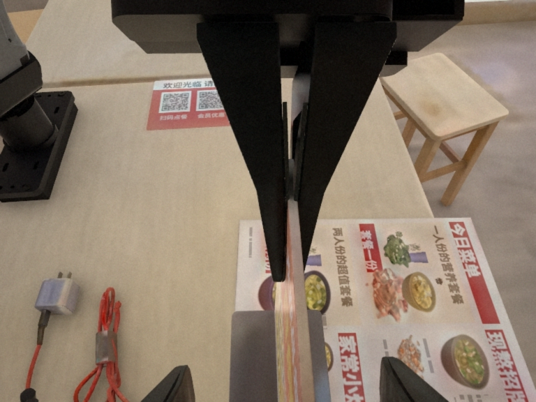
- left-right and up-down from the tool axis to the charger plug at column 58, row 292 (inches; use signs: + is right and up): -9.0, -6.1
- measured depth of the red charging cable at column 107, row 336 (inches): 14.8
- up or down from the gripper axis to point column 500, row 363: down
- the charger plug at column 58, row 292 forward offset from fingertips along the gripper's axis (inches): 10.6
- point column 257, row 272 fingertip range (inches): 13.8
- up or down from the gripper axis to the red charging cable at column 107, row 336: down
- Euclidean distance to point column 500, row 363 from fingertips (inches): 15.3
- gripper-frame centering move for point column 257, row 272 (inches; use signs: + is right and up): -0.7, -6.2
